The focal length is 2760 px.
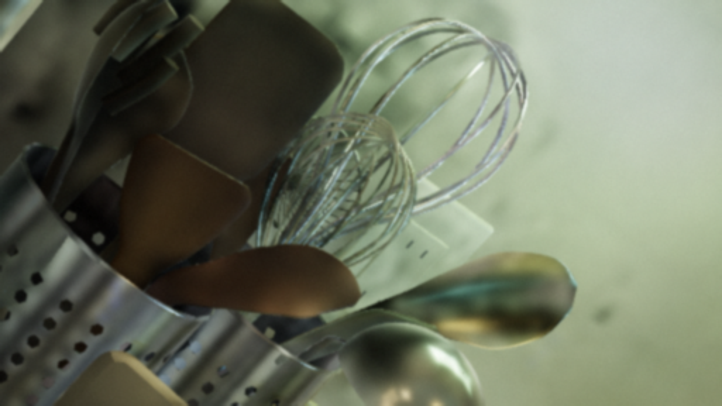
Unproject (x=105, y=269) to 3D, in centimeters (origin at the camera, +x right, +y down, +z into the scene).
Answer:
(-11.8, 3.1, 127.1)

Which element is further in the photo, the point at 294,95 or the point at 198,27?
the point at 294,95

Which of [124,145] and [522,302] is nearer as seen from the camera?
[124,145]

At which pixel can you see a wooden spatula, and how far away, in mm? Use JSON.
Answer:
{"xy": [151, 237], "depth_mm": 1332}

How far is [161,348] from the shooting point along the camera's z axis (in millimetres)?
1308

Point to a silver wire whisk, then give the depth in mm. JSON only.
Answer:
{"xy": [495, 50], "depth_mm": 1484}

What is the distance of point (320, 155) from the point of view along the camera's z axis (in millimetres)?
1463

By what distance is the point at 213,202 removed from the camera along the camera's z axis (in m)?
1.333

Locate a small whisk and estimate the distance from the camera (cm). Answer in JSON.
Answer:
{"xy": [384, 136], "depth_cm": 138.4}

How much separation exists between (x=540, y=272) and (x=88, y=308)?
28.9 cm

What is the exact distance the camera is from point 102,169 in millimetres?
1336

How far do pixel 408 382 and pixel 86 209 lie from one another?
0.192 metres

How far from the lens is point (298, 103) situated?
1.368 metres

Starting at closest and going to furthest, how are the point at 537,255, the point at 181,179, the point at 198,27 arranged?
the point at 198,27 → the point at 181,179 → the point at 537,255

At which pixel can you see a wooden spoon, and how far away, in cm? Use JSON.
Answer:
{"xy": [289, 267], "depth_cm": 134.4}

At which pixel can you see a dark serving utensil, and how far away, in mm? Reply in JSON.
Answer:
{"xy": [143, 74], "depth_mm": 1239}

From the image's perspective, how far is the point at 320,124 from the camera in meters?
1.386

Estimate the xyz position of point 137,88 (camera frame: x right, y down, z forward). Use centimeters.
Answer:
(-10.0, -5.2, 123.8)

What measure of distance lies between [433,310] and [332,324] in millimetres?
63

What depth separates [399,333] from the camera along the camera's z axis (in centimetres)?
134.2

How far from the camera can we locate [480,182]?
58.32 inches

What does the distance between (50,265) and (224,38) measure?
152mm
